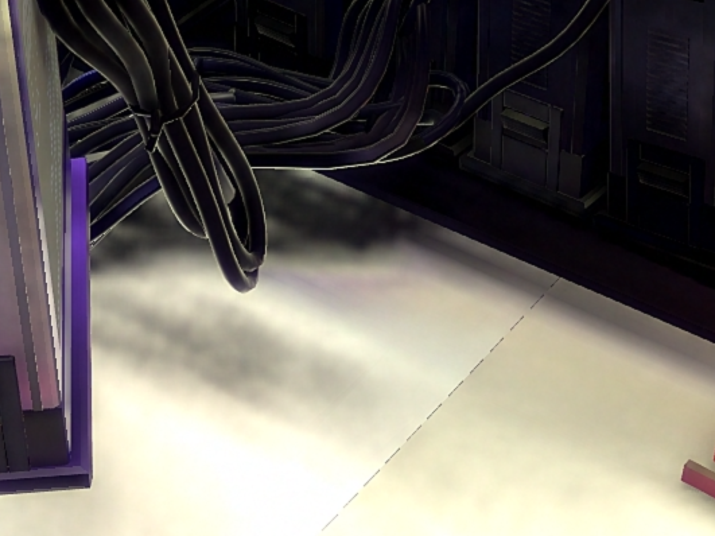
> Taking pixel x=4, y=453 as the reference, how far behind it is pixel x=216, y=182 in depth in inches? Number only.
1.7
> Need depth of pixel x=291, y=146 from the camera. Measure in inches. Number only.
12.0
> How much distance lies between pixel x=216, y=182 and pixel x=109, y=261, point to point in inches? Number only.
3.3
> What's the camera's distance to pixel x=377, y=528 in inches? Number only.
10.7
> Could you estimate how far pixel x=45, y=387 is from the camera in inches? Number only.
7.9
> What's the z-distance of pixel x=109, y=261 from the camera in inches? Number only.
12.9
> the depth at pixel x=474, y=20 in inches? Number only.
13.1
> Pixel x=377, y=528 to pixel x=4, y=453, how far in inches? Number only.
3.4
